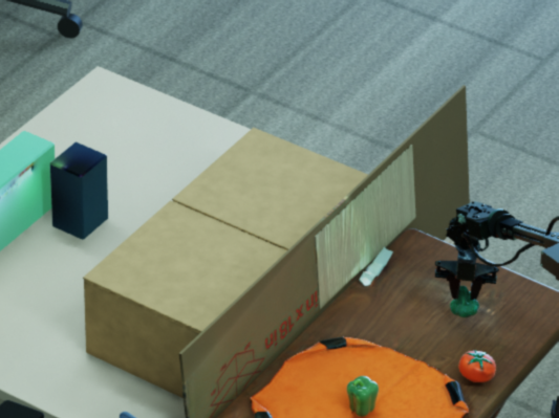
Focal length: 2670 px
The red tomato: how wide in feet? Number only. 0.2
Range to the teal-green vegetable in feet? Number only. 14.2
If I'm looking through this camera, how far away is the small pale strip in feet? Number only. 14.7
